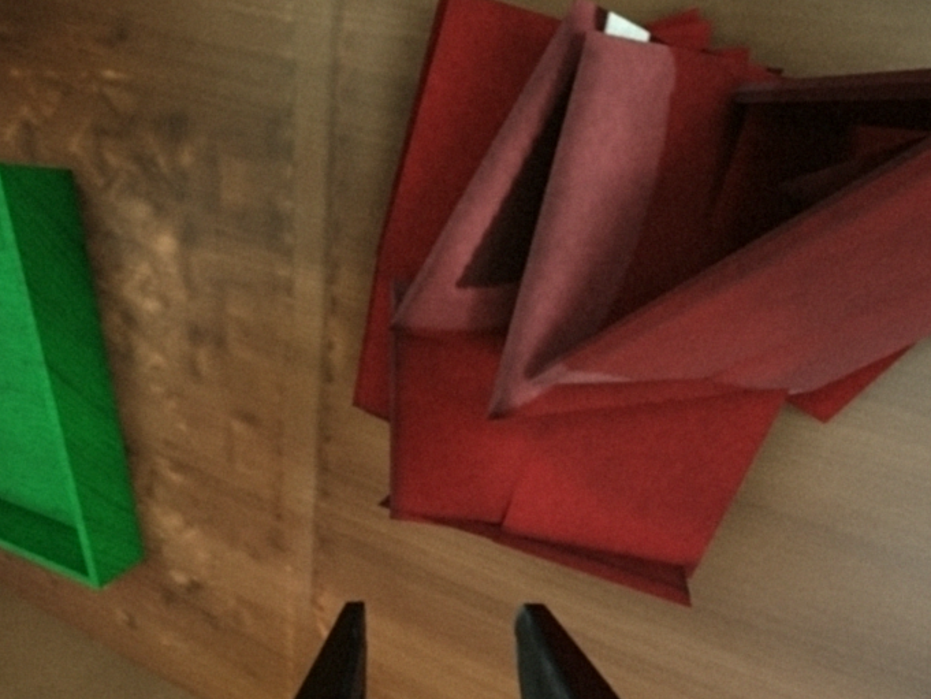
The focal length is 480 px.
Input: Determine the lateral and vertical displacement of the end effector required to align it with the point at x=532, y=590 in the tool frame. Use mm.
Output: Right: 60 mm, down: 127 mm
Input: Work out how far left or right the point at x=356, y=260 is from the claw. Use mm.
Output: Left: 32 mm
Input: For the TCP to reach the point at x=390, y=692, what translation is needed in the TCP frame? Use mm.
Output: Left: 19 mm, down: 248 mm, forward: 129 mm
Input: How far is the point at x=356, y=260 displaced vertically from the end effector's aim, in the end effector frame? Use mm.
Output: Up: 33 mm
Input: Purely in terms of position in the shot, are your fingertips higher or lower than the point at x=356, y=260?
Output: Lower
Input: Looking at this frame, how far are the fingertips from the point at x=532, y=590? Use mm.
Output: Roughly 182 mm
